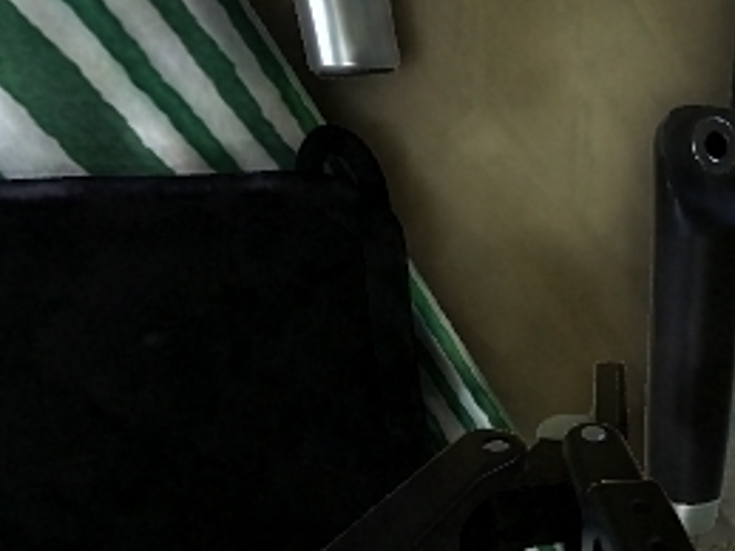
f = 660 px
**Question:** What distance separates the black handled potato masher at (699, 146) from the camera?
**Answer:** Its depth is about 17.0cm.

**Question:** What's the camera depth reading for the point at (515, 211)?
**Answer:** The point at (515, 211) sits about 18.5cm away.

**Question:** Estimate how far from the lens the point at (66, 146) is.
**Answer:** I'd estimate 15.6cm.

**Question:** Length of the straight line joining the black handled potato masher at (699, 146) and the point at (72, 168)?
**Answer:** About 14.4cm, straight-line.

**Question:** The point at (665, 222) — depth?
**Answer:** About 17.2cm from the camera.

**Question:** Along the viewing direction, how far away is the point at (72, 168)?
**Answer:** The point at (72, 168) sits about 16.0cm away.

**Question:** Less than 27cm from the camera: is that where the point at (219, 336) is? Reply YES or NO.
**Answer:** YES

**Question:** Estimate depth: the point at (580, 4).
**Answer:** About 17.7cm.

